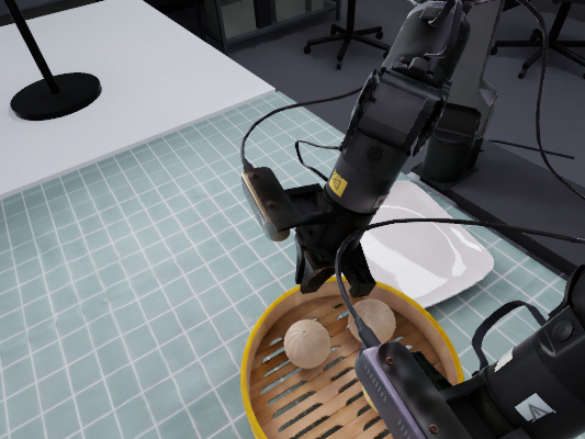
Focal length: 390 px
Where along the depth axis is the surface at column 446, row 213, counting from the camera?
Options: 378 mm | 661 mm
661 mm
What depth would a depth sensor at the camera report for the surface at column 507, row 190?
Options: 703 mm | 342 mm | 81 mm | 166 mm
703 mm
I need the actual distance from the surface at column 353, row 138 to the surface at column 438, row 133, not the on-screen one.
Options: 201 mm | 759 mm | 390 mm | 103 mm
390 mm
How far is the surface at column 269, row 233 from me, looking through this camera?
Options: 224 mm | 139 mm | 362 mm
362 mm
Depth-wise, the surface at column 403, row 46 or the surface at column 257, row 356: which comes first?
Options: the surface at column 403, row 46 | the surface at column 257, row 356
the surface at column 403, row 46
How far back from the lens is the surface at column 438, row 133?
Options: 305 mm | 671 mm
671 mm
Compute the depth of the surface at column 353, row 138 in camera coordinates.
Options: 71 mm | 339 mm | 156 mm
339 mm
